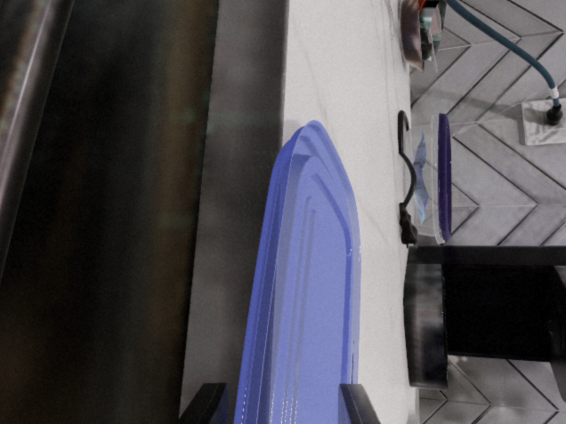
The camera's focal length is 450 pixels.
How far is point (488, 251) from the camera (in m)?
0.588
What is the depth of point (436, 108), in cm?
80.0
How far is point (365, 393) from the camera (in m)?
0.099
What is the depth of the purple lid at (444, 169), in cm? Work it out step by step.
Actual size ~ 16.7 cm
Endpoints: (444, 113), (444, 240)
Size in the image = 240 - 113 = 127 px
Distance = focal length * actual size / size in the image = 450 * 16.7 / 127 = 59.2 cm
